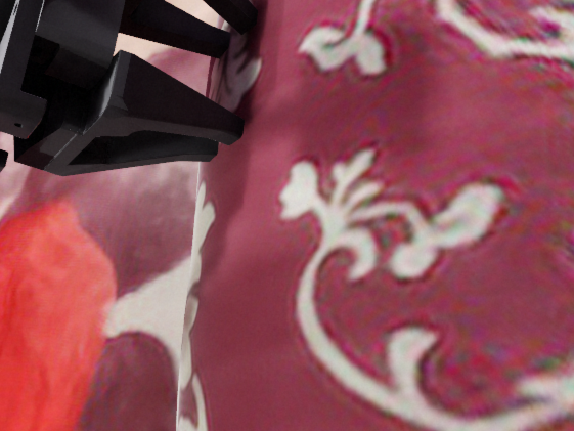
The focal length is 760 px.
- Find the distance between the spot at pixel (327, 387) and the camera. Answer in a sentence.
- The depth is 8.0in.
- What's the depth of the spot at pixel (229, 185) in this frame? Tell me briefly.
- 10.5in.
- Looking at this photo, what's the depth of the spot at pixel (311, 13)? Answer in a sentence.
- The depth is 10.2in.
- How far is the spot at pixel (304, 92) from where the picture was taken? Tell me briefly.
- Roughly 9.8in from the viewpoint.
